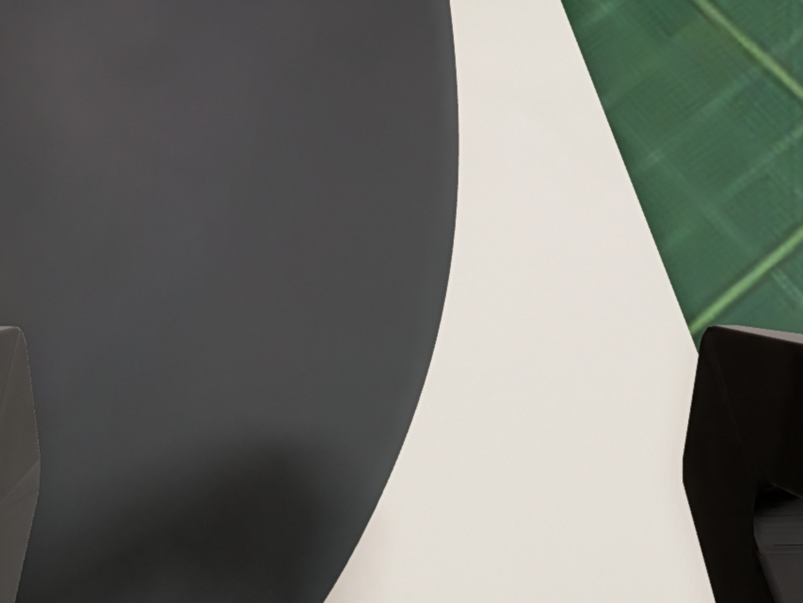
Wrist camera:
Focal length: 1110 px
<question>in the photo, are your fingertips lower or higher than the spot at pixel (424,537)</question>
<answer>Higher.</answer>
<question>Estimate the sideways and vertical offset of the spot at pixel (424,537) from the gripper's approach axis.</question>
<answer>Right 0.9 centimeters, down 3.5 centimeters.</answer>
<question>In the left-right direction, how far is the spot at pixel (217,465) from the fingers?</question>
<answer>Left 1.6 centimeters.</answer>
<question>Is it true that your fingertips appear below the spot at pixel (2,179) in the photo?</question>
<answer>Yes.</answer>
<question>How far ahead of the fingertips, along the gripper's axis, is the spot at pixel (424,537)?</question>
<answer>2.9 centimeters.</answer>
